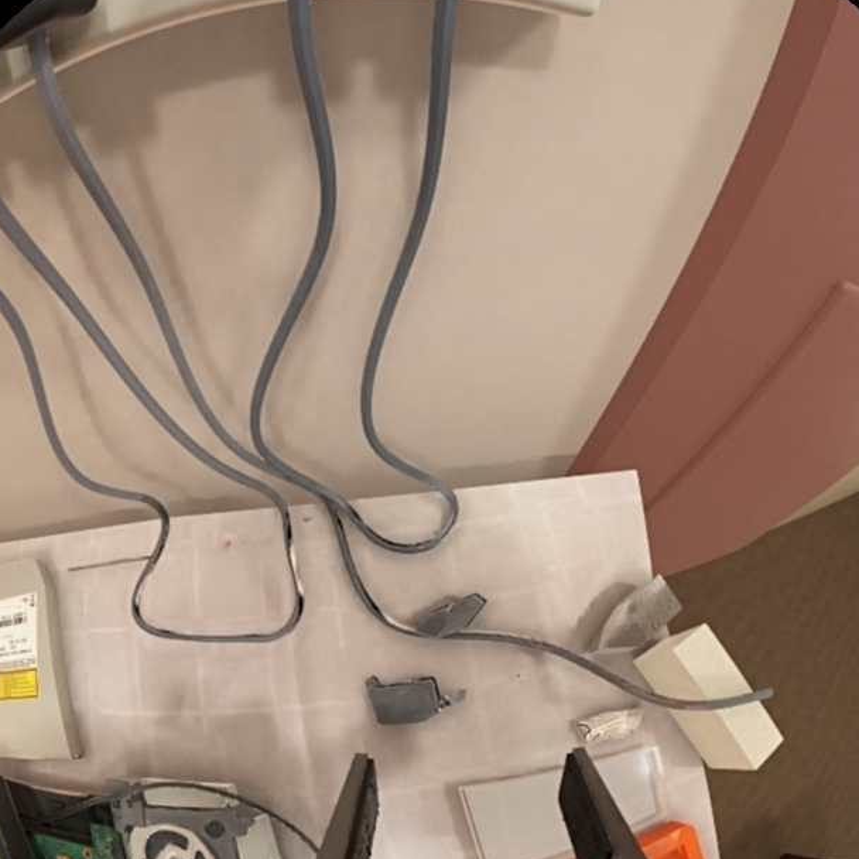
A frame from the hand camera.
The off-center distance of the small beige fragment at (605, 726) from the gripper centerline is 74 mm right.
The forward offset of the small beige fragment at (605, 726) from the gripper's fingertips along the tool axis is 65 mm.
Right now, the light grey optical drive at (13, 656) is 270 mm from the gripper tips.
